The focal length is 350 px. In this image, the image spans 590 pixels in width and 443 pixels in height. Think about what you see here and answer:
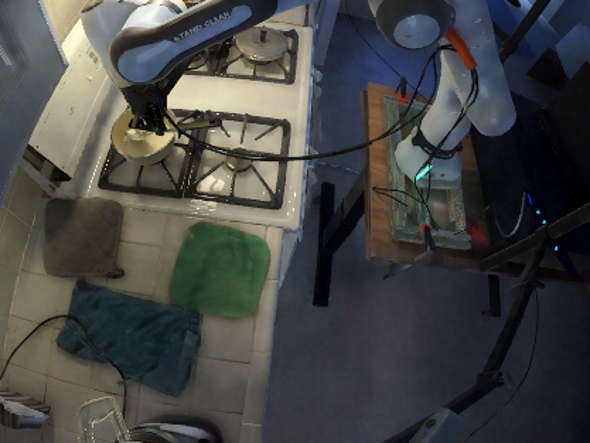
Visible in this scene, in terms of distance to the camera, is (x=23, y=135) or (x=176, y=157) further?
(x=176, y=157)

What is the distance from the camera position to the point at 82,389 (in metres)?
0.57

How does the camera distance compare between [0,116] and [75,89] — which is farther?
[75,89]

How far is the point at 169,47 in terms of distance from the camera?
16.19 inches

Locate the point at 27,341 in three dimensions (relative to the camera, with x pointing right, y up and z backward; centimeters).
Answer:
(-59.5, -26.5, -57.6)

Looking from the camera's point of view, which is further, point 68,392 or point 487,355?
point 487,355

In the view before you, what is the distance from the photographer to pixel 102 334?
2.020 ft

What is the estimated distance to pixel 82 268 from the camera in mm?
658

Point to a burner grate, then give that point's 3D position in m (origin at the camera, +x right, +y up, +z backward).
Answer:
[286, 79], at (-0.021, 0.413, -0.954)

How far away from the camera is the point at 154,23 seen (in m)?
0.41

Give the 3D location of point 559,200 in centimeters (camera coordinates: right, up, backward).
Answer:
(77.8, 7.1, -81.2)

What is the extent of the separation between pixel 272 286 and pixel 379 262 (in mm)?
1176

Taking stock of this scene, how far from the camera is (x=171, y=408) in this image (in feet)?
1.95

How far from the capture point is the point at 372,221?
905 mm

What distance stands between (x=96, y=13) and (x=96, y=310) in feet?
1.89

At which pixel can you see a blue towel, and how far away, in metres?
(133, 341), 0.625 metres

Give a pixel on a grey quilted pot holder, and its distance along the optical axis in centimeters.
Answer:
(89,232), 69.2 centimeters

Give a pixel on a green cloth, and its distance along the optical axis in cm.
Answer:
[218,256], 72.4 cm

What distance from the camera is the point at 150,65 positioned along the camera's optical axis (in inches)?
16.70

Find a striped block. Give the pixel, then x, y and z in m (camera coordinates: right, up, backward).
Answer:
(12,404), at (-0.503, -0.324, -0.409)

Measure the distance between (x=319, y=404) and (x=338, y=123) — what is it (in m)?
1.60

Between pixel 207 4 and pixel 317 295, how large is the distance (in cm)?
133.4
